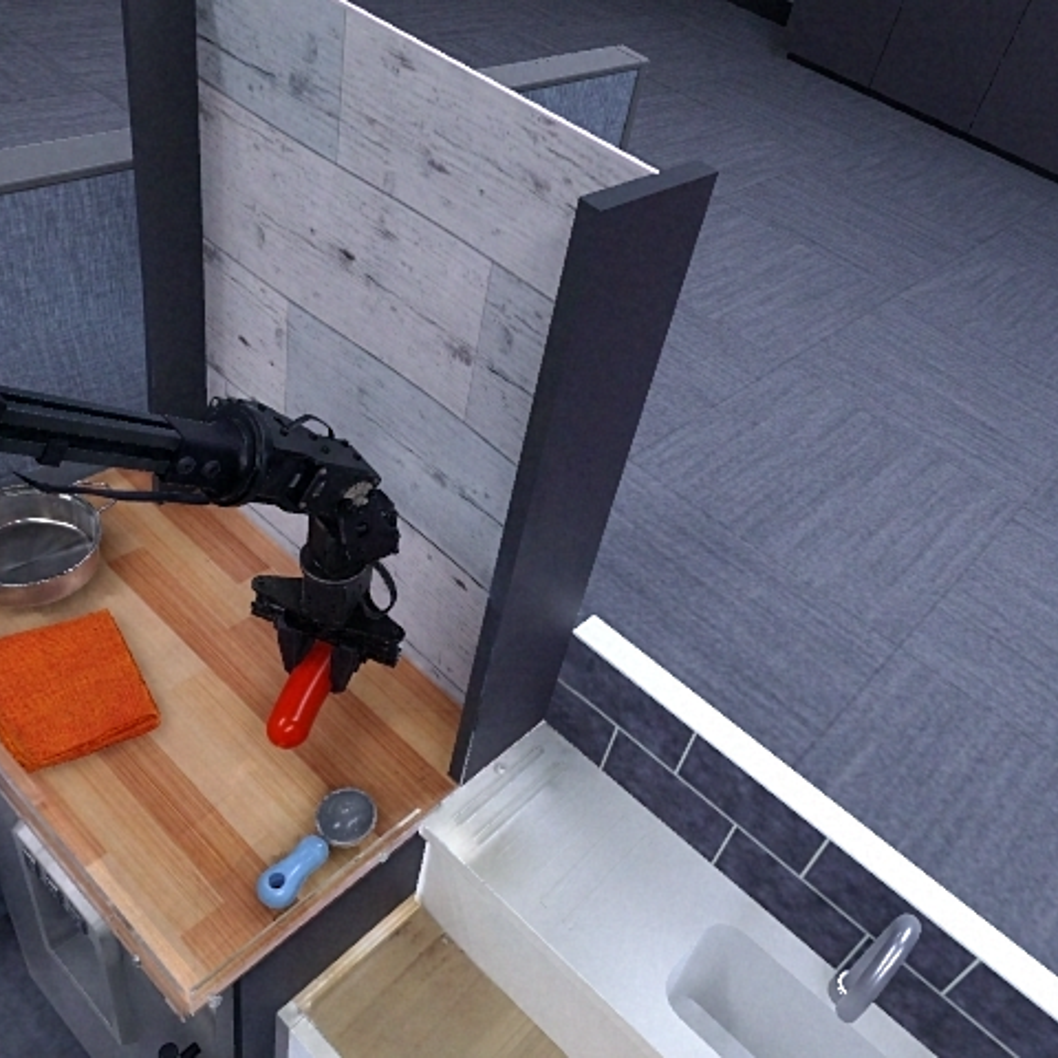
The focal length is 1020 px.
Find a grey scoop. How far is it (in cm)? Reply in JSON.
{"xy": [353, 823], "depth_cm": 63.3}
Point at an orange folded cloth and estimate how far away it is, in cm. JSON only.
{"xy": [78, 697], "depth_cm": 65.2}
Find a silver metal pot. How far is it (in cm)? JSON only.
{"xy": [5, 532], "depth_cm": 74.8}
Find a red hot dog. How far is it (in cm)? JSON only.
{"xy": [298, 719], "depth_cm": 62.0}
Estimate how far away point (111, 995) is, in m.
0.732
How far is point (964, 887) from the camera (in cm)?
141.7
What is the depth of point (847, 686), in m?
1.653
